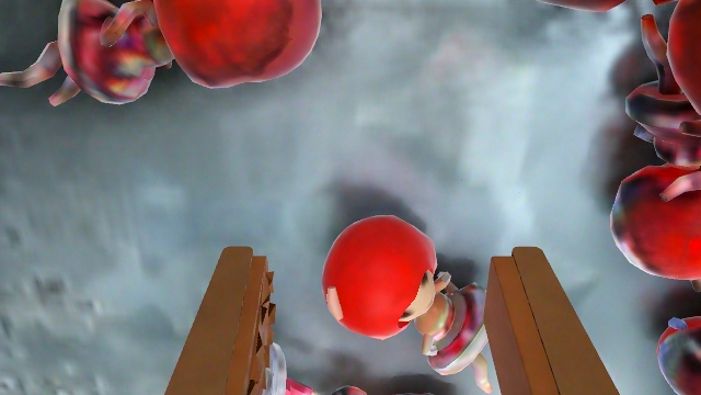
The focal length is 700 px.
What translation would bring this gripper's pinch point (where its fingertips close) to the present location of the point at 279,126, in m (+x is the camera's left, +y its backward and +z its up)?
(0.016, -0.010, 0.025)

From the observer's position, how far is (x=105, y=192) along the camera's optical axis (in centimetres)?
12.3

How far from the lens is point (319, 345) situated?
5.83 inches

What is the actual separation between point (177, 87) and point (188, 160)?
14mm

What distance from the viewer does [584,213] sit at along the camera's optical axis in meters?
0.12

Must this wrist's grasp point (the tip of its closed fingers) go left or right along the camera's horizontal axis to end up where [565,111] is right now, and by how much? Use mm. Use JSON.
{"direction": "right", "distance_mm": 30}

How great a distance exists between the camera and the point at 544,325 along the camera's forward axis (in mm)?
87

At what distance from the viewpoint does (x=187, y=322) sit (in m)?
0.14

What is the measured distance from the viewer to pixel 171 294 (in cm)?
13.9

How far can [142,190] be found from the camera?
0.401 feet

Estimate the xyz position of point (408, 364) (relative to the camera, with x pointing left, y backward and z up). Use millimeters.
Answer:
(-12, -152, -36)

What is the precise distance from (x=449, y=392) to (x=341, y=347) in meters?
0.03

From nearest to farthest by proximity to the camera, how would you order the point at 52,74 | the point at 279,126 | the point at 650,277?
the point at 52,74, the point at 279,126, the point at 650,277

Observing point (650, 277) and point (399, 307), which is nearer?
point (399, 307)

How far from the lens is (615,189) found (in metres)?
0.12

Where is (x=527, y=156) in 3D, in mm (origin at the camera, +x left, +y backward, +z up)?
(-30, -117, 7)

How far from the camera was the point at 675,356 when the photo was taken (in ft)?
0.43

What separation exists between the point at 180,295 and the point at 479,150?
0.214ft

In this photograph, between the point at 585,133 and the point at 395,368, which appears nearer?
the point at 585,133

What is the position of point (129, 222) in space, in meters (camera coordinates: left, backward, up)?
(0.040, -0.127, -0.004)

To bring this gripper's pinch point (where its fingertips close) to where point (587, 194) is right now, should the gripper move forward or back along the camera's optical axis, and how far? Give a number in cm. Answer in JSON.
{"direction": "forward", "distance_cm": 1.9}

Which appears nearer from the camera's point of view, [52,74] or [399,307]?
[52,74]

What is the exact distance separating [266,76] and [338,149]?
0.03 metres

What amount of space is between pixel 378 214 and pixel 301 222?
0.046 ft

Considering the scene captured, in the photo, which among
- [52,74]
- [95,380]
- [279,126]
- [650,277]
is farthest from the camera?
[95,380]

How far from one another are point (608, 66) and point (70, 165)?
8.8 cm

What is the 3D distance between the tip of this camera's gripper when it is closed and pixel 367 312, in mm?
11
